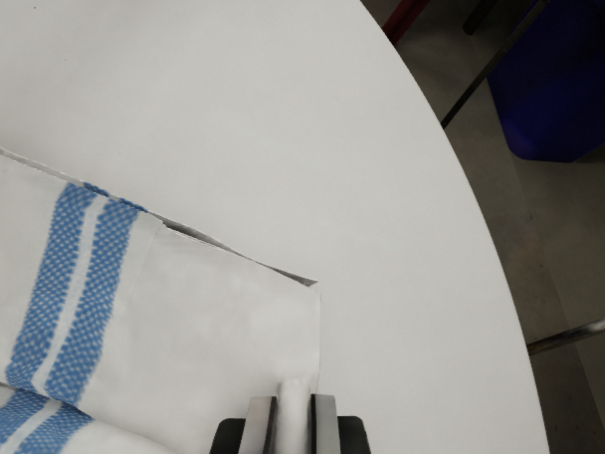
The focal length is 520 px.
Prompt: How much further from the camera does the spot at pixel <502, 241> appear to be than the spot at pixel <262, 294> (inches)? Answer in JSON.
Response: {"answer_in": 41}

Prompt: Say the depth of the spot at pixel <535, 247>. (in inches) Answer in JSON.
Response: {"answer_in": 48}

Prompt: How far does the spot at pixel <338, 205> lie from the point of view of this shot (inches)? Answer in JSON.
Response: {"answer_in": 10}

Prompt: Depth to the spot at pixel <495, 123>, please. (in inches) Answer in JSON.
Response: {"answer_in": 53}

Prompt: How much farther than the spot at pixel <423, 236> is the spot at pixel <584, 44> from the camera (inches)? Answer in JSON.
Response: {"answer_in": 32}

